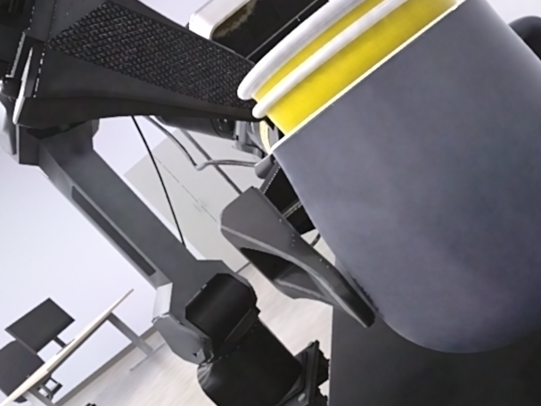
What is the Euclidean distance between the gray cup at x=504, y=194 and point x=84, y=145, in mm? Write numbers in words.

Four hundred seventy-nine millimetres.

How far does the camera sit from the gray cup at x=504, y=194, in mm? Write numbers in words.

Ninety-six millimetres.

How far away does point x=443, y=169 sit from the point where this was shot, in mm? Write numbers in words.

Ninety-eight millimetres.

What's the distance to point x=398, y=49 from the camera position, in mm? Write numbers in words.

Ninety-eight millimetres.

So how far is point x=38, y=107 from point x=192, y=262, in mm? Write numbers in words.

Three hundred ninety-nine millimetres.

